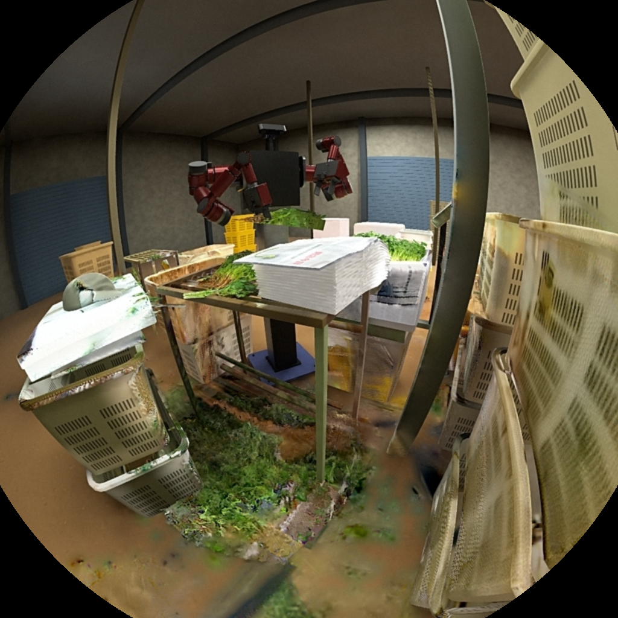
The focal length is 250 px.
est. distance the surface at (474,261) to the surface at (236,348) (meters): 1.5
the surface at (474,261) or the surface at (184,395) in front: surface at (474,261)
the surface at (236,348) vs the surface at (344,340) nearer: surface at (344,340)
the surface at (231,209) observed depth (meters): 1.0
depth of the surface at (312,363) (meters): 1.7
